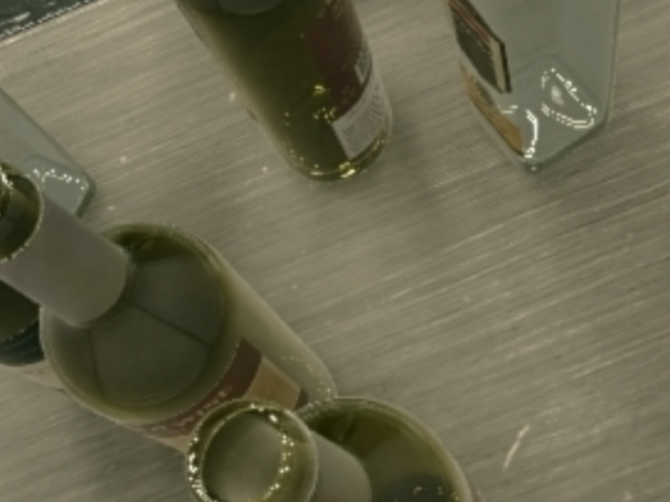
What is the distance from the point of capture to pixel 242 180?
576 mm

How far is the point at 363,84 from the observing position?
49.0 centimetres

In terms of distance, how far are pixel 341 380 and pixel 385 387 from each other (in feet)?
0.08

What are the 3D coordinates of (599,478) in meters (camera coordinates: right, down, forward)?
(0.127, 0.109, 0.474)

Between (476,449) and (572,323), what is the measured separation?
0.08 meters

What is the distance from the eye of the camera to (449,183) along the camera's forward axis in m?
0.55

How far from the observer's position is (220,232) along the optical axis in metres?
0.57

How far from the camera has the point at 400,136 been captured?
22.14 inches

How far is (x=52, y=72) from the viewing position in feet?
2.10

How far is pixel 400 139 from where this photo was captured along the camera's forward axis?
22.12 inches

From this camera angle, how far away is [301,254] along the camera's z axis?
551 millimetres

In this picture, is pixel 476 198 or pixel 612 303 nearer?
pixel 612 303

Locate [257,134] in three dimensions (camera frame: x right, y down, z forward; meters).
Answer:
(-0.048, -0.072, 0.586)

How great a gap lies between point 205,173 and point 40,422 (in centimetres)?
17.2

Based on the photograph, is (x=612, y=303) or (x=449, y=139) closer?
(x=612, y=303)

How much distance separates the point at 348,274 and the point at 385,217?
0.128 ft

